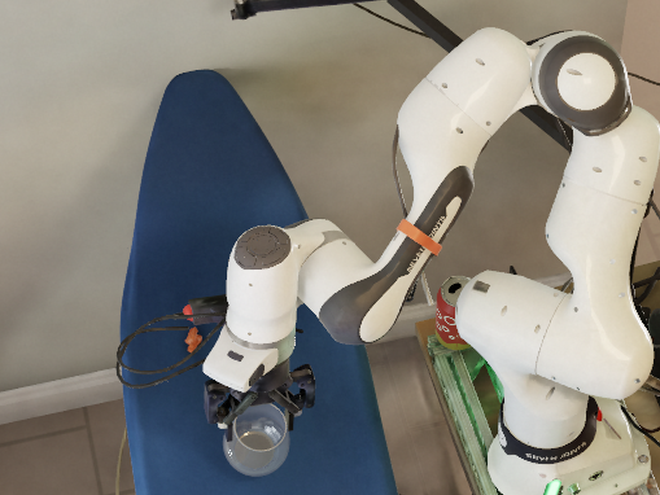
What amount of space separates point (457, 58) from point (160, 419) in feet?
2.32

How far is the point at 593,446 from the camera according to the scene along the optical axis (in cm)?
265.3

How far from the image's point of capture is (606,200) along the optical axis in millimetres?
2396

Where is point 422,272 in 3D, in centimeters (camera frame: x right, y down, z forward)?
(11.3, 3.1, 240.4)

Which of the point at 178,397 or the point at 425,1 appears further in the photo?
the point at 425,1

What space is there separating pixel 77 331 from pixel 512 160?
0.86 m

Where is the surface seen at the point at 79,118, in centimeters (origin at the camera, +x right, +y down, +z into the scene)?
(-40.1, -20.7, 313.8)

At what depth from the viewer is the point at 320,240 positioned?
241.4 centimetres

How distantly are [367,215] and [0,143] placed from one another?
726mm

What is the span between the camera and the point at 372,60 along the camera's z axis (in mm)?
3191

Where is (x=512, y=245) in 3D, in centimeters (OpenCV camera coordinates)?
(34.7, -0.4, 373.0)

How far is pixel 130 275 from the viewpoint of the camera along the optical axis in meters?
2.89

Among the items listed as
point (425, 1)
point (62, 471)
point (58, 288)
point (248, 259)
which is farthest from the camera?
point (62, 471)

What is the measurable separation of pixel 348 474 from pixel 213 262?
403mm

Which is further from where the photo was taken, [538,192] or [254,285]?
[538,192]

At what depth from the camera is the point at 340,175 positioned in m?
3.42

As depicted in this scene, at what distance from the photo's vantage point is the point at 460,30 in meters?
3.18

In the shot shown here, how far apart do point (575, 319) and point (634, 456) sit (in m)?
0.37

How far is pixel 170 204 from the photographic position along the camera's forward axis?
2957 millimetres

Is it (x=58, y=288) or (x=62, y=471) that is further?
(x=62, y=471)

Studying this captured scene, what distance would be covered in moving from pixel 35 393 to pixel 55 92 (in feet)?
2.82

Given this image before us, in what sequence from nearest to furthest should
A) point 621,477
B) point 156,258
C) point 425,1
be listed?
point 621,477
point 156,258
point 425,1

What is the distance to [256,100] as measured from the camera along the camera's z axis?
126.16 inches
